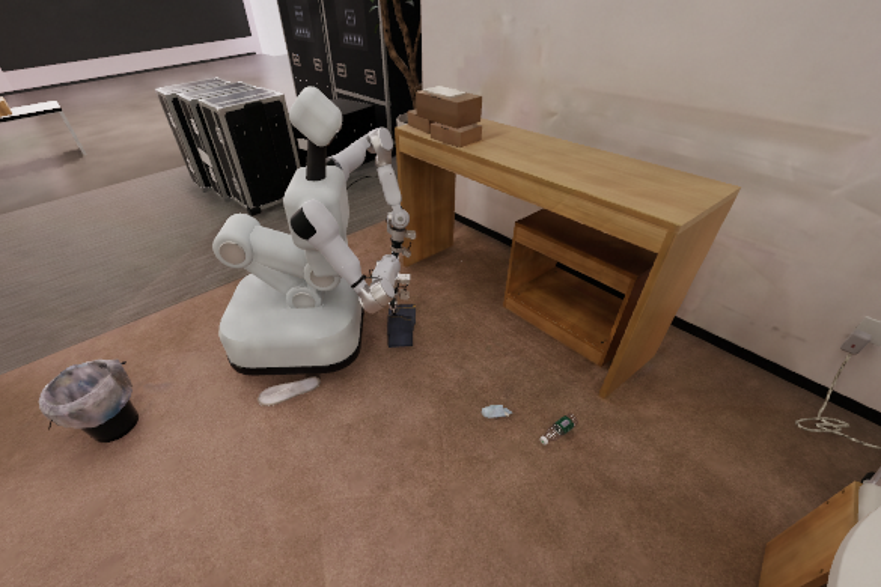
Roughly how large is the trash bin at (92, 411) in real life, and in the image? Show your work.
Actual span ≈ 31.3 cm
Opposite edges: (79, 364), (95, 440)
Span in the image = √((95 - 79)² + (440 - 364)²) = 78 px
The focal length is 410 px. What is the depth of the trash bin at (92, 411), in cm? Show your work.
Distance from the camera = focal length × actual span / span in the image = 410 × 31.3 / 78 = 164.5 cm
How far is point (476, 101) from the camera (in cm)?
171.7
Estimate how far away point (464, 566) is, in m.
1.27
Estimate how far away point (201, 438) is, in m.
1.67
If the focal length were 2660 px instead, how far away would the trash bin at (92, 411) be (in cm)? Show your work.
Distance from the camera = focal length × actual span / span in the image = 2660 × 31.3 / 78 = 1067.4 cm
